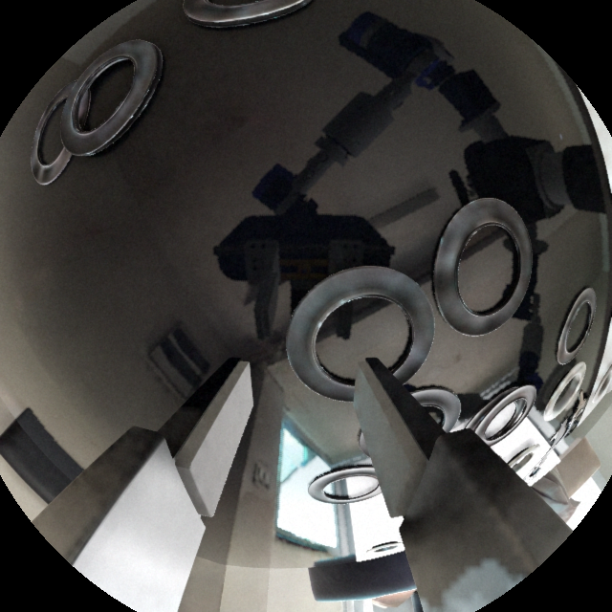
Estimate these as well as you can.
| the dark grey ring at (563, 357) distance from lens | 10.9 centimeters |
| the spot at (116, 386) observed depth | 11.3 centimeters |
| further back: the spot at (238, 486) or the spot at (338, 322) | the spot at (238, 486) |
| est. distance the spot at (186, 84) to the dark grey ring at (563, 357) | 29.0 centimeters |
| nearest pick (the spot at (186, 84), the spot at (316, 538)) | the spot at (186, 84) |
